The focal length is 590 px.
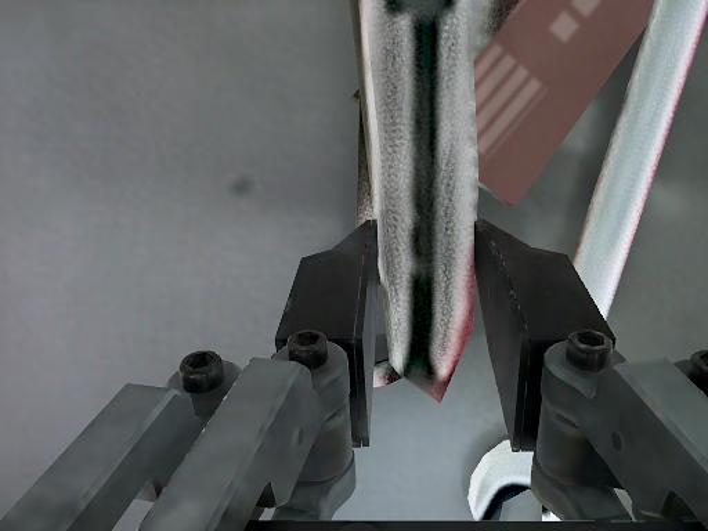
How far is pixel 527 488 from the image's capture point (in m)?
0.160

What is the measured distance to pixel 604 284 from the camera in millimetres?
154

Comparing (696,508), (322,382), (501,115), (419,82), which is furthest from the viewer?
(501,115)

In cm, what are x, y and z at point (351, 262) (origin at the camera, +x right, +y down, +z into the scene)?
(0.0, -0.1, 10.3)

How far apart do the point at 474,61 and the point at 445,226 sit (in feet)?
0.145

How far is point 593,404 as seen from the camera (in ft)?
0.216

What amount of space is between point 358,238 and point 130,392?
65mm

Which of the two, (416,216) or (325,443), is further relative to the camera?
(416,216)

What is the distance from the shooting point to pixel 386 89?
0.123 metres

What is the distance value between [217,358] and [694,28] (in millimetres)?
144

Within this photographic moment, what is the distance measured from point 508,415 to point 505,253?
0.093 feet

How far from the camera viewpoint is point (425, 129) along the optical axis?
126mm

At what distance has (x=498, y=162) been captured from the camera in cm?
14.7

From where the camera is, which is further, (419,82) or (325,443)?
(419,82)

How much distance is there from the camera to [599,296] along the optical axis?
0.154 m

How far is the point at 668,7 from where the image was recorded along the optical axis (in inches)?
5.64

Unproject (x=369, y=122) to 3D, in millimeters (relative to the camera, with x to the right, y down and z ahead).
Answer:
(3, -31, 128)
